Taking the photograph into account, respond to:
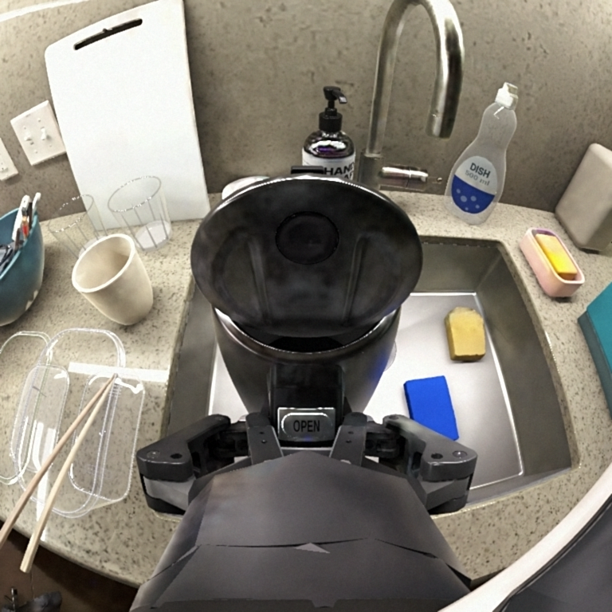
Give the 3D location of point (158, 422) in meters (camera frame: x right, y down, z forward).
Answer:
(-0.165, 0.130, 0.293)

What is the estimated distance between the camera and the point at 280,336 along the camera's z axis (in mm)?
395

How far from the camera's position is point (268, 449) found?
105mm

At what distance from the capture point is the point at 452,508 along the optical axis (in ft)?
0.308

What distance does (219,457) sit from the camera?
142 mm

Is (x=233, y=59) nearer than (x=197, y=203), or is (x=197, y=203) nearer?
(x=233, y=59)

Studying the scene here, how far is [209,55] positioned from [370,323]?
43.1cm

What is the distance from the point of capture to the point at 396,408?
0.458 metres

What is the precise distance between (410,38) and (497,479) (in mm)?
688

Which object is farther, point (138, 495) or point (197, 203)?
point (197, 203)

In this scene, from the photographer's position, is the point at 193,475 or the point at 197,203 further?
the point at 197,203

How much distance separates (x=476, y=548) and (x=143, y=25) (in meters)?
0.754

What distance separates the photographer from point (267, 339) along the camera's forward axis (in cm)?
37.8

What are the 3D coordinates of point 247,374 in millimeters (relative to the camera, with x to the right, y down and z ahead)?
(-36, 42, 181)

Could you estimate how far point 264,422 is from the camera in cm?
14.1

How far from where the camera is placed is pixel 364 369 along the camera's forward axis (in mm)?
175

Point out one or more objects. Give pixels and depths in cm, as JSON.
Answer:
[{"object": "kettle", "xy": [339, 250], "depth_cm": 11.1}, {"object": "clear dish soap bottle", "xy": [483, 190], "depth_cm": 41.6}, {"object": "hand soap bottle", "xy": [328, 151], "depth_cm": 35.8}, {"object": "pink soap dish", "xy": [550, 283], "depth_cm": 37.6}, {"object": "beige cup", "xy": [104, 277], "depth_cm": 35.3}, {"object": "wooden chopstick", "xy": [74, 452], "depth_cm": 21.0}]

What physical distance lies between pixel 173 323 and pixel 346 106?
40.4 cm
